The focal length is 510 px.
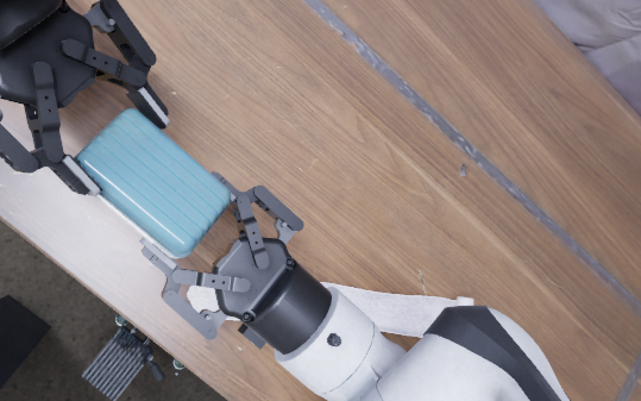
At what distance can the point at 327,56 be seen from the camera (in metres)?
0.686

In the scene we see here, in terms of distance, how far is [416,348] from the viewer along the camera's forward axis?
1.374 ft

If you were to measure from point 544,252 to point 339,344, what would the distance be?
1.565ft

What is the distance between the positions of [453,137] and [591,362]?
399 millimetres

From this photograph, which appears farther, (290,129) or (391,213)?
(391,213)

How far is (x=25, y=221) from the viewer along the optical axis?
1.755 feet

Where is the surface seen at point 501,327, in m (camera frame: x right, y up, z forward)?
(0.131, -0.093, 0.391)

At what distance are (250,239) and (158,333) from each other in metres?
0.217

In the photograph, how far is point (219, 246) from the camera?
0.614 metres

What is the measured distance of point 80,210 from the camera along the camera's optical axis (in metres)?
0.557

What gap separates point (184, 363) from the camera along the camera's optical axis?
23.19 inches

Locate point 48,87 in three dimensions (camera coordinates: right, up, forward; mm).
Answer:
(-186, 77, 327)

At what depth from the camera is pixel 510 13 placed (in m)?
0.805

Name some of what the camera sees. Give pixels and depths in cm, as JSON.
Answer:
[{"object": "teal case", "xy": [142, 156], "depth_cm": 38.8}]

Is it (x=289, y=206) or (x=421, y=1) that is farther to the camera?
(x=421, y=1)

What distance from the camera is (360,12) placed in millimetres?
710

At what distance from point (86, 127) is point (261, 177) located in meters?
0.218
